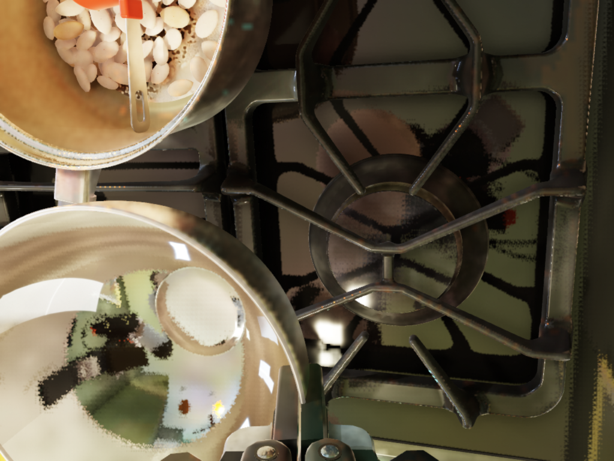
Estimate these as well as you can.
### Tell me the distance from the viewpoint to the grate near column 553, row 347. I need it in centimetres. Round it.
32

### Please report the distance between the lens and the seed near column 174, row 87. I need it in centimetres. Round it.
32

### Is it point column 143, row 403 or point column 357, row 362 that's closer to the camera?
point column 143, row 403

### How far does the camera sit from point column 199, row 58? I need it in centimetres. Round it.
31

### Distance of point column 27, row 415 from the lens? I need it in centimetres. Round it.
20

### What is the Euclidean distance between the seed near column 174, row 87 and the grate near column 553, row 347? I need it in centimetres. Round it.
28

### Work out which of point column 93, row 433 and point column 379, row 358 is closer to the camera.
point column 93, row 433

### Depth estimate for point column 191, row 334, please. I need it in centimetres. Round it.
22

